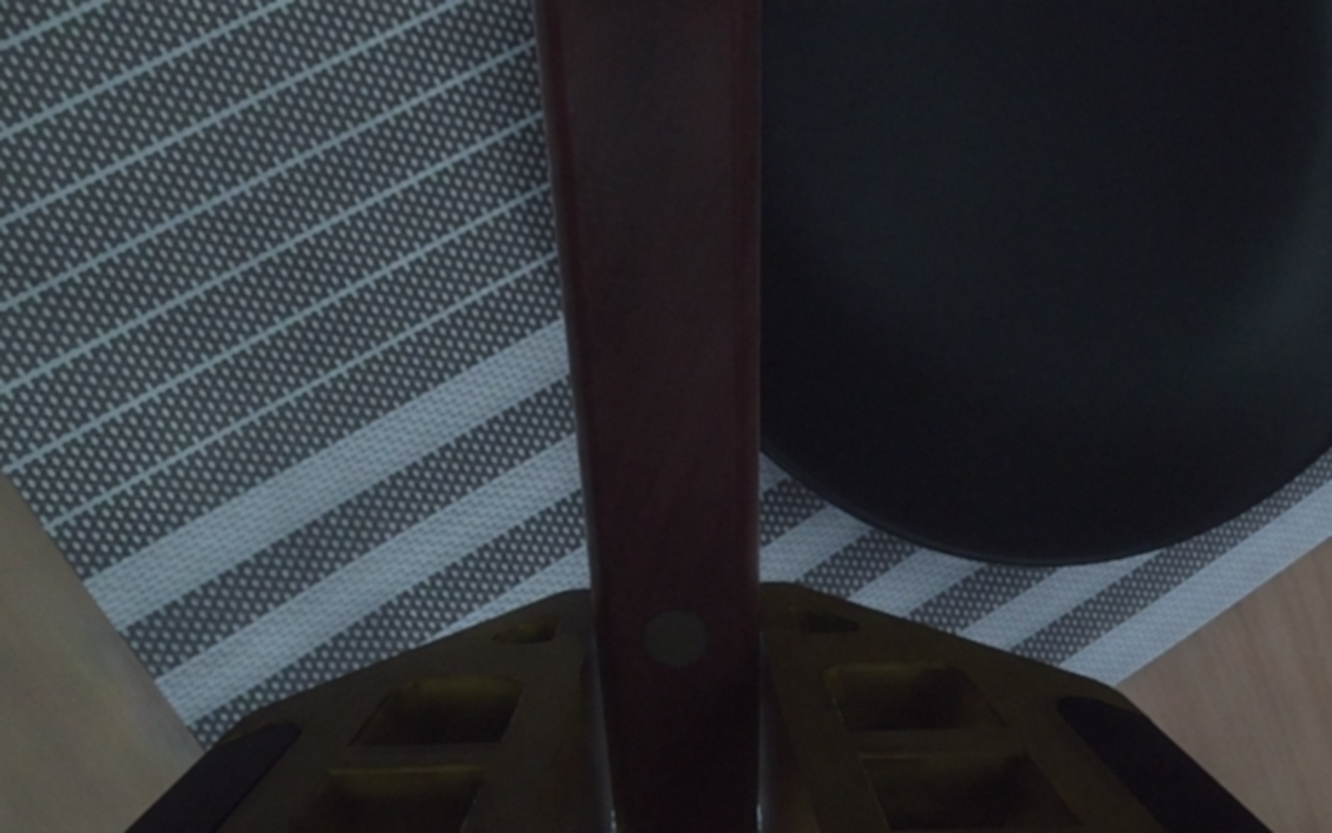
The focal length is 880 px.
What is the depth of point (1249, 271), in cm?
20.6
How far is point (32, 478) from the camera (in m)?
0.163
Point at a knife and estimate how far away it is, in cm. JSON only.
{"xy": [649, 181], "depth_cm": 6.2}
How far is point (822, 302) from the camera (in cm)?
18.2
